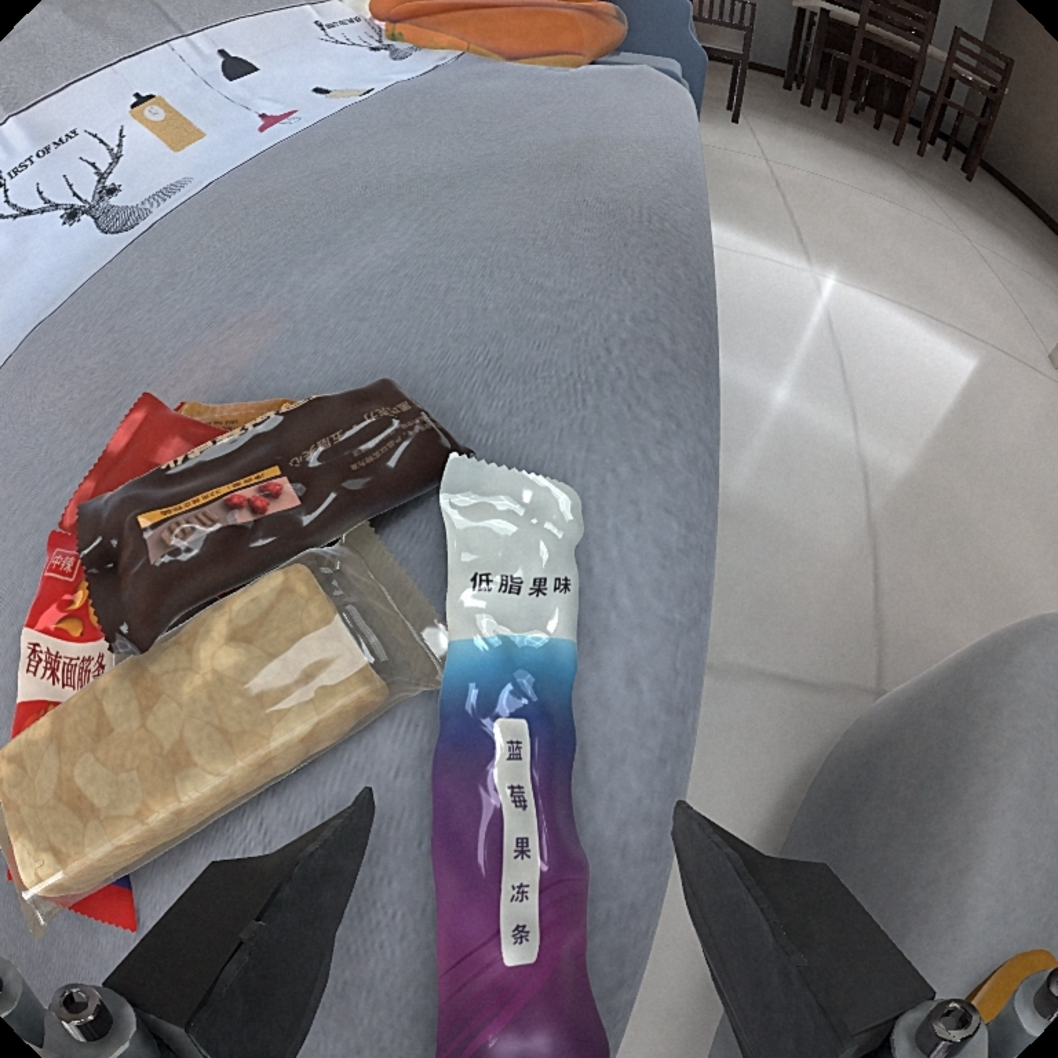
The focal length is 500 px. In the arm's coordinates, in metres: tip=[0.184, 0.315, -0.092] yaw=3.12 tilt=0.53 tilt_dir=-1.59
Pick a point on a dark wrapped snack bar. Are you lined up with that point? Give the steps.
Dark wrapped snack bar: pixel (294, 456)
Where the gripper would land: (518, 811)
Error right in the picture ≈ -0.059 m
Error up in the picture ≈ 0.081 m
Picture right, in the arm's axes = (cos(yaw), sin(yaw)) = (cos(3.12), sin(3.12)) = (-1.000, 0.022)
Picture up, in the arm's axes = (-sin(yaw), cos(yaw)) = (-0.022, -1.000)
Move = error right × picture right + error up × picture up = -0.059 × (-1.000, 0.022) + 0.081 × (-0.022, -1.000) = (0.057, -0.082) m
New position = tip + move = (0.184, 0.315) + (0.057, -0.082) = (0.241, 0.233) m
Length of the move = √(0.057² + (-0.082)²) = 0.100 m
Lined up (within 0.02 m)? 0.100 ≥ 0.02, so no
